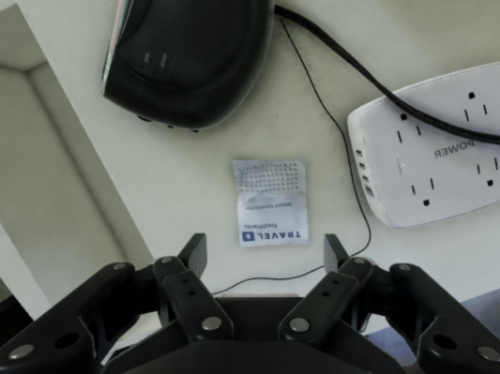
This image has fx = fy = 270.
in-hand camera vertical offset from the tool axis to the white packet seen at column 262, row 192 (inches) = 0.9 up
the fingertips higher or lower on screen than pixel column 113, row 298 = higher
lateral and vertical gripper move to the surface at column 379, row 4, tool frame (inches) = 3.3 to the right and 6.6 up
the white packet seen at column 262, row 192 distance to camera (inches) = 8.9
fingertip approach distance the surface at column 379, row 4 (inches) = 2.2
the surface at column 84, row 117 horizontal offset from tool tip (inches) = 5.8 to the left
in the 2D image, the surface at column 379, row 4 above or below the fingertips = above
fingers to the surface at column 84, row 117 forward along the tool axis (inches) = 2.3
